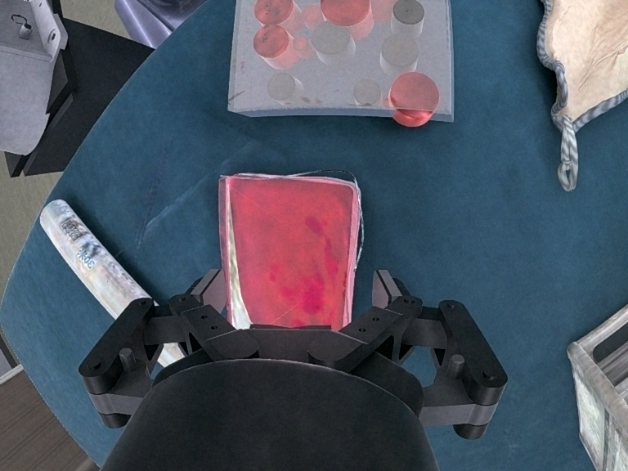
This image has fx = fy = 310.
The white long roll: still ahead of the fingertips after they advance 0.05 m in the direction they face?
nope

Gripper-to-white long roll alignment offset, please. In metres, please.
0.178 to the left; 0.001 up

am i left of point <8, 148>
nope

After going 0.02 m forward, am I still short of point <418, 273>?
nope

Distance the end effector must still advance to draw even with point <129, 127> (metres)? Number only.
0.058

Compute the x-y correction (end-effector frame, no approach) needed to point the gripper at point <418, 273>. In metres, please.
0.075 to the right; 0.001 up

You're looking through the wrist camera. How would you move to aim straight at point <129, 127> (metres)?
0.139 to the left; 0.102 up

